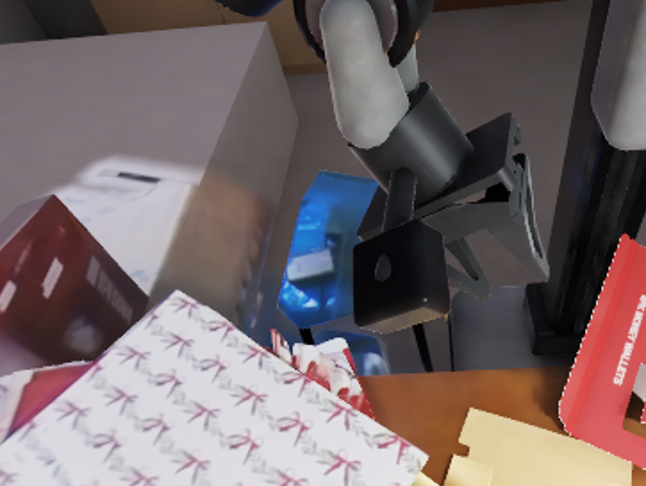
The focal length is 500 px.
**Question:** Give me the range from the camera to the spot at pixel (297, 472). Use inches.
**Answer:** 12.8 inches.

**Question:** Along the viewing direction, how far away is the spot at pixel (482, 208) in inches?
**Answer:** 10.0 inches.

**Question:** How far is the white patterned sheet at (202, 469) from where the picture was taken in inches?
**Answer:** 13.7 inches.

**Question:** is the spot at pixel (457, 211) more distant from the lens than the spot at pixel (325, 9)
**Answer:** Yes.

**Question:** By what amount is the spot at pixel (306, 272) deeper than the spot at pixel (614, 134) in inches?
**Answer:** 18.8 inches.

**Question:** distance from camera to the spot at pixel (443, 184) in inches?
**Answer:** 10.2 inches.

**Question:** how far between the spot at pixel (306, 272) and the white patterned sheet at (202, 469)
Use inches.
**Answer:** 21.8 inches.

